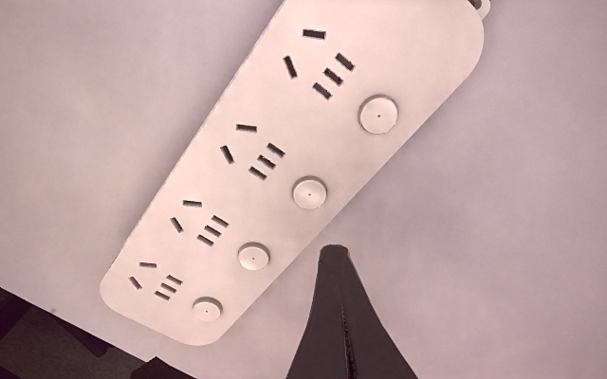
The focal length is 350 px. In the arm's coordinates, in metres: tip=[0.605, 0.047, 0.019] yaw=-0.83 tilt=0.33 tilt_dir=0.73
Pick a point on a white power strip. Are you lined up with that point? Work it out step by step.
White power strip: pixel (315, 118)
Where the gripper would land: (325, 199)
Offset right in the image ≈ -0.004 m
Offset up in the image ≈ 0.035 m
Image right, in the arm's axes = (cos(yaw), sin(yaw)) = (cos(-0.83), sin(-0.83)) = (0.675, -0.738)
Image up, in the arm's axes = (-sin(yaw), cos(yaw)) = (0.738, 0.675)
Move = offset right * image right + offset up * image up = -0.004 * (0.675, -0.738) + 0.035 * (0.738, 0.675) = (0.023, 0.027) m
New position = tip + move = (0.605, 0.047) + (0.023, 0.027) = (0.628, 0.074) m
Length of the move = sqrt(0.023^2 + 0.027^2) = 0.035 m
Lined up (within 0.02 m)? 0.035 >= 0.02, so no
